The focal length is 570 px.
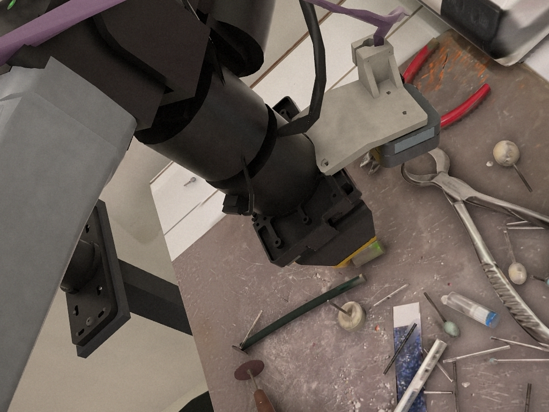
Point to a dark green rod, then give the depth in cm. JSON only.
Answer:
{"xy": [251, 339], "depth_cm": 51.6}

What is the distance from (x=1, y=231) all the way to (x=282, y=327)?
0.346 m

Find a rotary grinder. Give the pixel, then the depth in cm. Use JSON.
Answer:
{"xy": [250, 369], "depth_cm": 49.2}

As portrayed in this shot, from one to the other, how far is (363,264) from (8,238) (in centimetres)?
33.7

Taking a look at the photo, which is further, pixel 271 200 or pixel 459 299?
pixel 459 299

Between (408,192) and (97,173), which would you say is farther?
(408,192)

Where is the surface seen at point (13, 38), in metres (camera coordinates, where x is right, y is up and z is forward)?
(-0.090, 0.057, 0.197)

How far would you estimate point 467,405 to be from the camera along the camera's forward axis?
15.26 inches

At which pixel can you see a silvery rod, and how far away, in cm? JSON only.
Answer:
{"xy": [432, 354], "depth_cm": 40.5}

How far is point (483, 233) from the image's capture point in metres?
0.433

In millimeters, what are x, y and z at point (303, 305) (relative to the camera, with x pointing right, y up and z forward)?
(25, -86, 497)

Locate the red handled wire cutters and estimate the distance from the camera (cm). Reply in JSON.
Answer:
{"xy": [461, 109], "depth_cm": 48.4}

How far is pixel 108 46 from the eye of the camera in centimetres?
22.5

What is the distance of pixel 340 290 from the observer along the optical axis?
48.1cm

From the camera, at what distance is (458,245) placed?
44.2cm

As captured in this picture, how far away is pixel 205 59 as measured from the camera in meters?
0.281

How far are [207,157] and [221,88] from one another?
3.6 cm

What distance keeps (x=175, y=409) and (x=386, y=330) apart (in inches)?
48.26

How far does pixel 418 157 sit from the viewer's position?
1.642ft

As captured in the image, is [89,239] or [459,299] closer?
[459,299]

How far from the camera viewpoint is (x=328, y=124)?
0.351 metres
